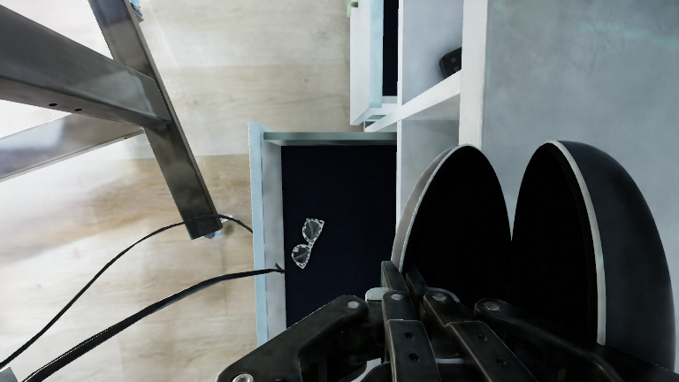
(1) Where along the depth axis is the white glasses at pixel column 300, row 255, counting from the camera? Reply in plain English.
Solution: In this image, the depth of the white glasses at pixel column 300, row 255 is roughly 676 millimetres.
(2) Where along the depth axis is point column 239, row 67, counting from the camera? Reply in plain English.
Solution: In this image, the depth of point column 239, row 67 is roughly 764 millimetres.
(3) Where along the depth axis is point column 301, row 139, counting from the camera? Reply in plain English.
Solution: In this image, the depth of point column 301, row 139 is roughly 446 millimetres.
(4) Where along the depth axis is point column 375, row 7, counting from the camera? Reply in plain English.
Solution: In this image, the depth of point column 375, row 7 is roughly 425 millimetres.
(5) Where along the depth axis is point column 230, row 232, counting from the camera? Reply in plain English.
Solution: In this image, the depth of point column 230, row 232 is roughly 810 millimetres.
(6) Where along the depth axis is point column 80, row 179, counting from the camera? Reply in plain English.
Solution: In this image, the depth of point column 80, row 179 is roughly 763 millimetres.
